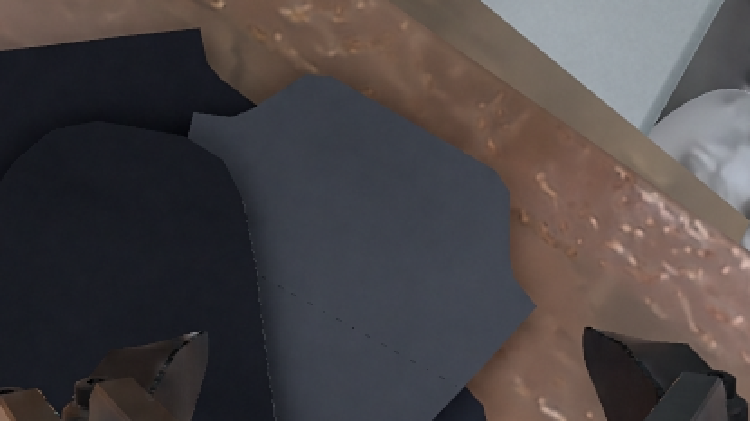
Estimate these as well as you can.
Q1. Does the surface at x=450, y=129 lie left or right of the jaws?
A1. Right

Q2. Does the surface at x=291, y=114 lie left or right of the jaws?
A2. Left

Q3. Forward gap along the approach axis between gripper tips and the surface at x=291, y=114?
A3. 69 millimetres

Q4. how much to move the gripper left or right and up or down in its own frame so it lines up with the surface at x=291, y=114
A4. Left: 28 millimetres, up: 44 millimetres

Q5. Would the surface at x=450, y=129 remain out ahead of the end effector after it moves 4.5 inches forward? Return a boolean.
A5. False

